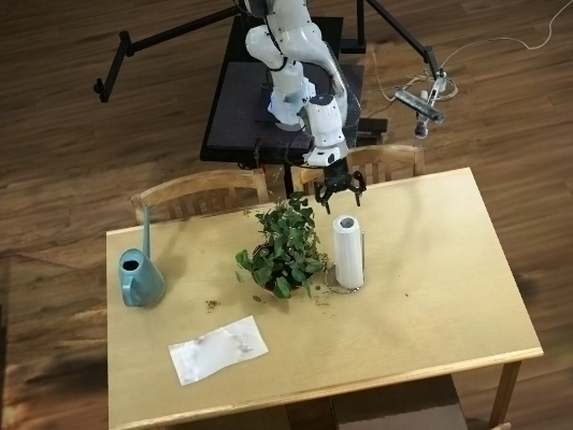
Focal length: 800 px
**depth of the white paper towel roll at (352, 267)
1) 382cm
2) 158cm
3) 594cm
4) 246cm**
4

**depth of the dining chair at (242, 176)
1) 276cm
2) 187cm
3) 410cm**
1

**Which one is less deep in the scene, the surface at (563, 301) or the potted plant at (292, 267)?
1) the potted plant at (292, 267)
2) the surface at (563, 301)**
1

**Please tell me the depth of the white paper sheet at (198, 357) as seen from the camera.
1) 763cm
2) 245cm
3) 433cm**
2

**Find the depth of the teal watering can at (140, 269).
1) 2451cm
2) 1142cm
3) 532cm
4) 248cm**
4

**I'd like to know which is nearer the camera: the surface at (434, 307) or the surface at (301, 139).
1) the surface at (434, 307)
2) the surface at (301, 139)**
1

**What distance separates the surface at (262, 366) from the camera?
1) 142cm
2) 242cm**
2

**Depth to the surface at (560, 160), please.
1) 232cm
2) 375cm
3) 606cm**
2

